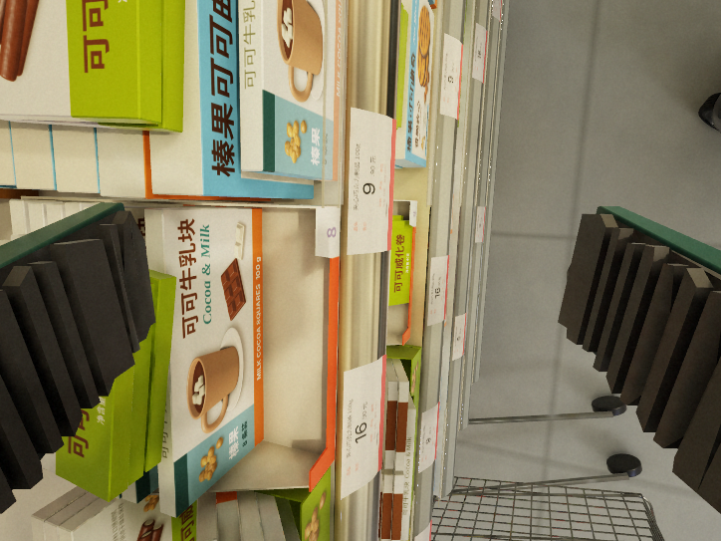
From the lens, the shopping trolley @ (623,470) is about 131.8 centimetres away.
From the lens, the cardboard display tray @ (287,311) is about 27.5 centimetres away.
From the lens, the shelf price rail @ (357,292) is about 26.4 centimetres away.
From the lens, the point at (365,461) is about 29.2 centimetres away.
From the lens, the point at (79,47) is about 15.5 centimetres away.
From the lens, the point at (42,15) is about 15.9 centimetres away.
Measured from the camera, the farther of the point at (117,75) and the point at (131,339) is the point at (117,75).
